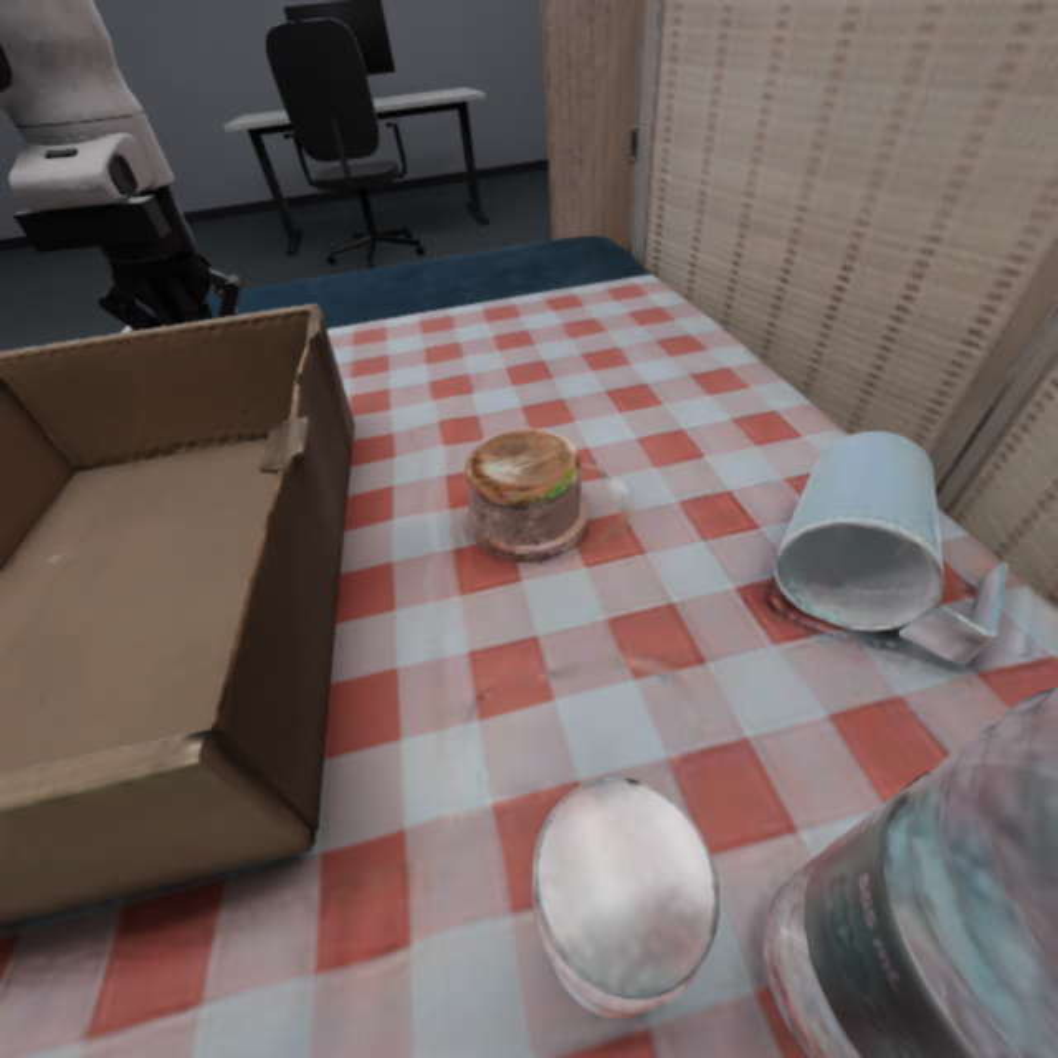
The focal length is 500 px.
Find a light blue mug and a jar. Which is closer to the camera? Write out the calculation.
Light blue mug: at (868, 485), depth ≈ 25.3 cm
Jar: at (546, 541), depth ≈ 32.1 cm
Compare the depths: 25.3 < 32.1
Closer to the camera: light blue mug
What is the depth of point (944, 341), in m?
0.497
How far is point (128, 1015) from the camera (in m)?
0.183
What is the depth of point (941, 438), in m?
0.538
